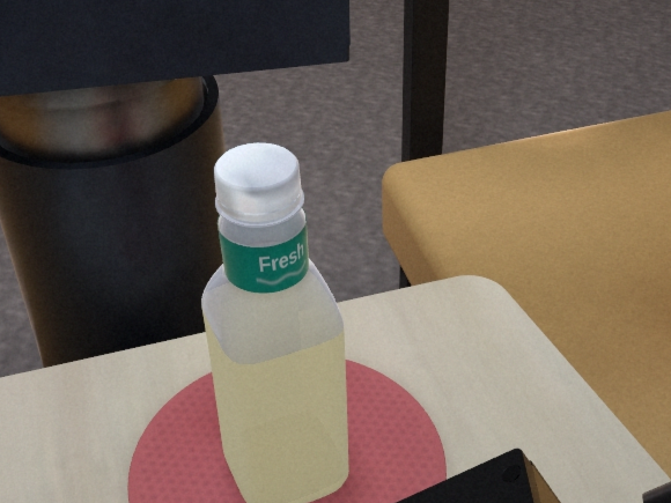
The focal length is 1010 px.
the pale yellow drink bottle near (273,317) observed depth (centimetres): 46
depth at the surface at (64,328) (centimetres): 69
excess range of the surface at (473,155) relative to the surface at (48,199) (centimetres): 75
